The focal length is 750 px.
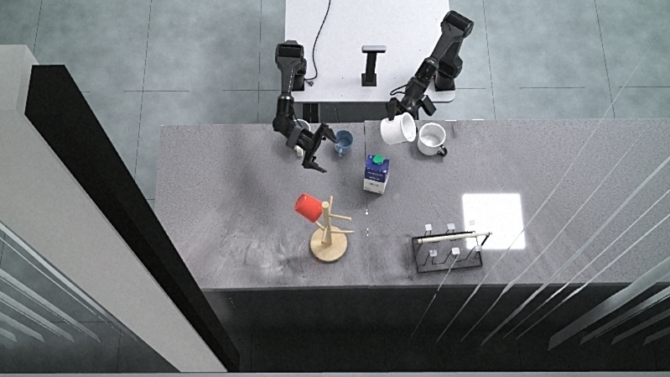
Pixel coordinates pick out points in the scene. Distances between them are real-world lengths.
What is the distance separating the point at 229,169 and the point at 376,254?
0.62m

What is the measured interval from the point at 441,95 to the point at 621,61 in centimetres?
146.2

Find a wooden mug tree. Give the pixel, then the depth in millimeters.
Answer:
(331, 243), 2619 millimeters

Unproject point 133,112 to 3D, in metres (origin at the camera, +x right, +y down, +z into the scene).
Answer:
(-1.028, -0.386, 3.796)

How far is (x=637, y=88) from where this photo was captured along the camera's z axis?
3.89 metres

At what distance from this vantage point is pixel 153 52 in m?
3.93

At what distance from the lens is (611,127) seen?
9.311ft

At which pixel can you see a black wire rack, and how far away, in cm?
(432, 240), 247.4 cm

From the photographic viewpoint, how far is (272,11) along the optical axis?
4.04 metres

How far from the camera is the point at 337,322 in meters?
3.20

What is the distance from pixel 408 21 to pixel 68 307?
1996 mm

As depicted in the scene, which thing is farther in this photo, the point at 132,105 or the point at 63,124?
the point at 132,105

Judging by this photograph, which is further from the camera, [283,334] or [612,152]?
[283,334]

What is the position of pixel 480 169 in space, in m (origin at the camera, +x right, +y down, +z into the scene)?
(0.531, -0.071, 2.766)

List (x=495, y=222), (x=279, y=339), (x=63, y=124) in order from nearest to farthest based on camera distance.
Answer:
1. (x=63, y=124)
2. (x=495, y=222)
3. (x=279, y=339)

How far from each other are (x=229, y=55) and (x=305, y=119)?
24.11 inches

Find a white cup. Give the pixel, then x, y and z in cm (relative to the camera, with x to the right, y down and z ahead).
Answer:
[393, 133], at (19.3, -17.9, 247.0)

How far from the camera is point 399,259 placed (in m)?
2.63

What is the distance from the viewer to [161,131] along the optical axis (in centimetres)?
280.5

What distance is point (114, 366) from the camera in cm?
331.8
